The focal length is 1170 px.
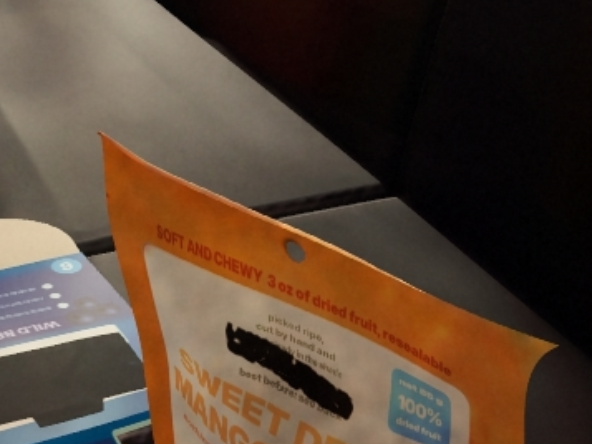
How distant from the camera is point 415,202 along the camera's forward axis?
132.1cm

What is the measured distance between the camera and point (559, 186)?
1122 mm

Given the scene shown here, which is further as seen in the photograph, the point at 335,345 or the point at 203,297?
the point at 203,297

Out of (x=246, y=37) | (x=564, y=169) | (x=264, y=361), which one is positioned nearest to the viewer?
(x=264, y=361)

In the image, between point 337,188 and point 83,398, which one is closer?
point 83,398

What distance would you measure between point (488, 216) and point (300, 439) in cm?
89.1

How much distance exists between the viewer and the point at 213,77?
1.653 metres

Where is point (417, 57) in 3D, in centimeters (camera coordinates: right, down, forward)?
(13.5, -18.4, 131.5)

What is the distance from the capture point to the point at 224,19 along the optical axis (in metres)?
1.730

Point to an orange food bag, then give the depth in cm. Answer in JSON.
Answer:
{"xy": [355, 439], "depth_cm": 33.6}

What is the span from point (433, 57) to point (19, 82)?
2.009ft

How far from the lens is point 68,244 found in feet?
2.338

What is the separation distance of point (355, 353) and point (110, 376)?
0.730ft

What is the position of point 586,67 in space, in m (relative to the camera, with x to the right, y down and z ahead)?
(0.267, -0.143, 1.095)

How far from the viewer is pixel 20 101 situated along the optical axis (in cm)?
153.6

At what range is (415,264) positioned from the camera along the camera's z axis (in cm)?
121.9

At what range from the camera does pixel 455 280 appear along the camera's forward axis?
1.195 m

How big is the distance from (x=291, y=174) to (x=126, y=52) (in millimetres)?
461
